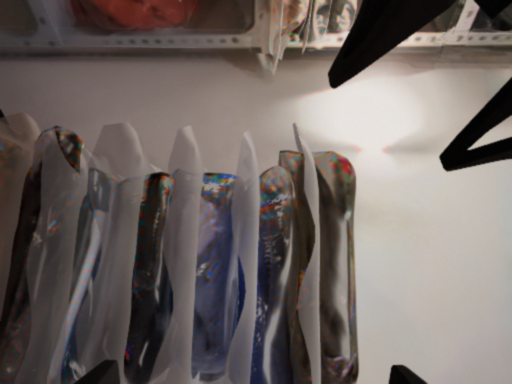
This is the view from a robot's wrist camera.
Operator: In this image, how far are the gripper's fingertips from the bagged olive garment at (329, 276)? I need it in centimetres. Roughly is fine. Answer in JSON.
Robot: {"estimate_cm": 19}
Operator: From fingertips to the bagged blue garment at (272, 330), what's the distance? I need it in centimetres. Roughly is fine. Answer in JSON.
Robot: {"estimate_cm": 18}
Operator: is pixel (9, 281) more right than the gripper fingers
Answer in JSON.
Robot: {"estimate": false}
